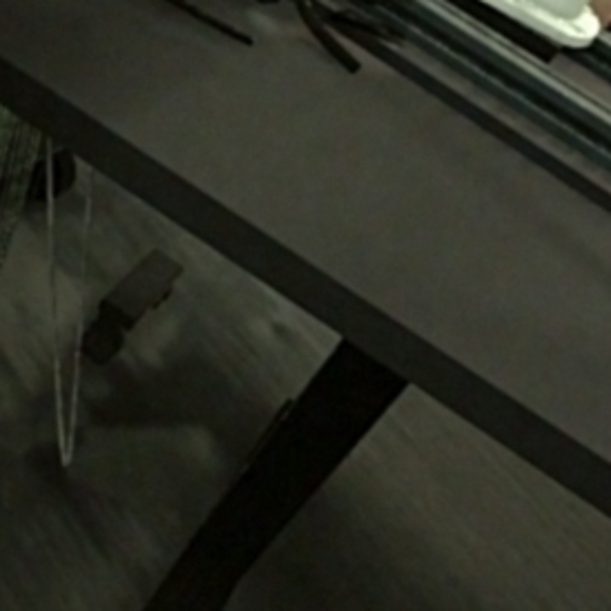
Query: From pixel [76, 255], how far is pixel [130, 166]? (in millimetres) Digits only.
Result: 1022
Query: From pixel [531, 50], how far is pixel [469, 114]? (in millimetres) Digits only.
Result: 96
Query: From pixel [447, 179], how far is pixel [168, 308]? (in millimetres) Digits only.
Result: 932
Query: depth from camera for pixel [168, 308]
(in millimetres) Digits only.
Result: 1409
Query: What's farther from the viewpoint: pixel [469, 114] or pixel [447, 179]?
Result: pixel [469, 114]
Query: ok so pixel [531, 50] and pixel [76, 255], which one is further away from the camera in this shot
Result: pixel [76, 255]
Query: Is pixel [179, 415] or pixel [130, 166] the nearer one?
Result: pixel [130, 166]
